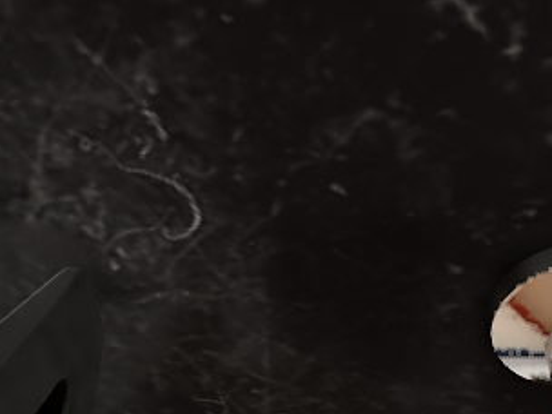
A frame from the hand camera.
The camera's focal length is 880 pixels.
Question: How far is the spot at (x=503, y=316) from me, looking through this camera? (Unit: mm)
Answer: 247

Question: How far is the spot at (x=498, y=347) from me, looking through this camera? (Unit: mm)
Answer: 257

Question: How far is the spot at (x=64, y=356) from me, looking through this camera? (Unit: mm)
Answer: 114

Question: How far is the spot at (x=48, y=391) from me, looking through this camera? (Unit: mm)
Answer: 109

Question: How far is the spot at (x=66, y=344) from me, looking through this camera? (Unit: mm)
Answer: 115

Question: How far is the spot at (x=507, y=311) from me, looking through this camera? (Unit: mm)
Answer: 246

